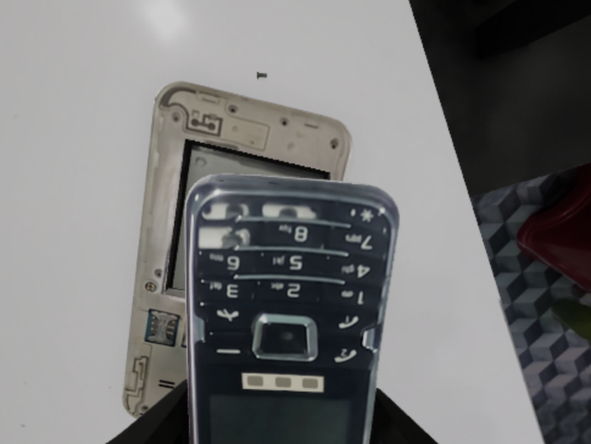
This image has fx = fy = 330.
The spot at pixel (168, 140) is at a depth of 11.9 centimetres.
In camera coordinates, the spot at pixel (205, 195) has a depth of 7.8 centimetres.
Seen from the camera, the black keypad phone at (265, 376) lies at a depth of 8.5 centimetres.
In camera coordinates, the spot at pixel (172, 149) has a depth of 12.0 centimetres.
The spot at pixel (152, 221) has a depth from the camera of 12.4 centimetres.
